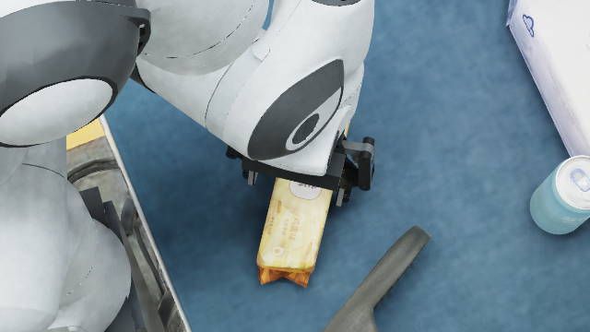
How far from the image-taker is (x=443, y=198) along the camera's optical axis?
4.511ft

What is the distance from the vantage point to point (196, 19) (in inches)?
31.02

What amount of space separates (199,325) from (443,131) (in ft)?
1.09

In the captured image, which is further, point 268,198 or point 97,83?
point 268,198

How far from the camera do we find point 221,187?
1375 millimetres

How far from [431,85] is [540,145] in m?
0.13

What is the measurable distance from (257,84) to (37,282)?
0.767 ft

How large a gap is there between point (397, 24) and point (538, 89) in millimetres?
169

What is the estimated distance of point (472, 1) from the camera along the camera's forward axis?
1.45 metres

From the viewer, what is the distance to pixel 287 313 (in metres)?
1.33

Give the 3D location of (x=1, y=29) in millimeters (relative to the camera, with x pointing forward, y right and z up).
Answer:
(659, -148, 68)

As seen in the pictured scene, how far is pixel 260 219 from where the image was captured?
1.36 m

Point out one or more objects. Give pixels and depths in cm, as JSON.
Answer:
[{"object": "yellow snack package", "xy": [308, 203], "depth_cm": 133.4}, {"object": "light blue drink can", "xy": [571, 195], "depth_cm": 125.8}, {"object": "shoe", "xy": [408, 249], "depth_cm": 127.2}]

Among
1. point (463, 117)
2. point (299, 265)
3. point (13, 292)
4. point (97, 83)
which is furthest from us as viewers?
point (463, 117)

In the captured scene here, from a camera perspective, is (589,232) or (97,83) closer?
(97,83)

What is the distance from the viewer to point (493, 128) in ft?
4.59

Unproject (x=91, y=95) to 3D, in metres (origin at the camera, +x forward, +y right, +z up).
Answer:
(0.689, -0.107, 0.037)

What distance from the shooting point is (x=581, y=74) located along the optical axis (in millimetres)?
1336
